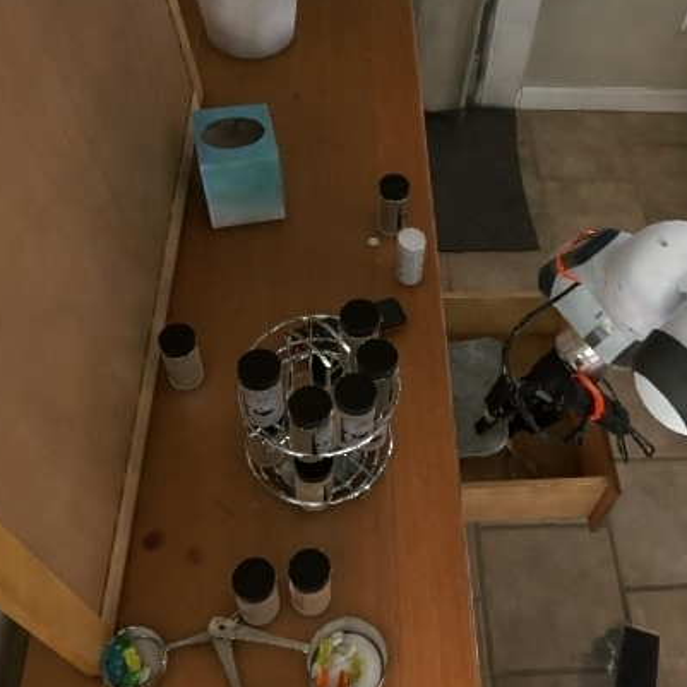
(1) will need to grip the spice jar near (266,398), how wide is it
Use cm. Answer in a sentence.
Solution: The spice jar near (266,398) measures 4.2 centimetres across.
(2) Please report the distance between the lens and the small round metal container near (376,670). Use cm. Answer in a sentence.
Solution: The small round metal container near (376,670) is at a depth of 93.3 centimetres.
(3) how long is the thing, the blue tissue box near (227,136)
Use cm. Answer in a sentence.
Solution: Measured end to end, the blue tissue box near (227,136) is approximately 16.9 centimetres.
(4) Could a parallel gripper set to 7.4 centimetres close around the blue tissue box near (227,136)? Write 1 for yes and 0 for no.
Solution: 0
